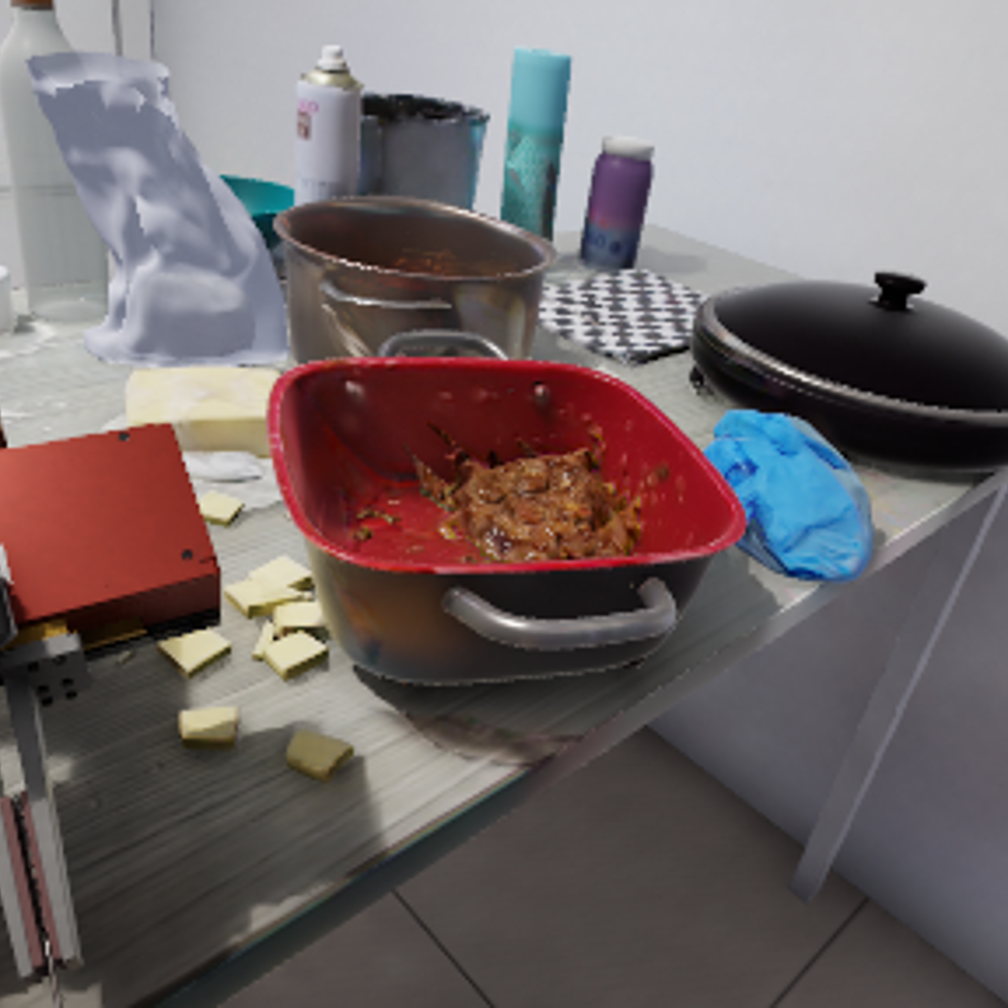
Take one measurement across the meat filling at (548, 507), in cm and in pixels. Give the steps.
Actual size ≈ 15.9 cm
Endpoints: (420, 484), (640, 524)
Size in pixels = √((640 - 420)² + (524 - 484)²) = 224 px
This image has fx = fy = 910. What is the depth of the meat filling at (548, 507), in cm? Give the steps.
Depth = focal length · actual size / size in pixels = 910 · 15.9 / 224 = 64.6 cm
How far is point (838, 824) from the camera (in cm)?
145.8
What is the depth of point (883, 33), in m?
1.20
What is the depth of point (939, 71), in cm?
115.9
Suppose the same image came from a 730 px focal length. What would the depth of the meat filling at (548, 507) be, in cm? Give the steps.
Depth = focal length · actual size / size in pixels = 730 · 15.9 / 224 = 51.8 cm
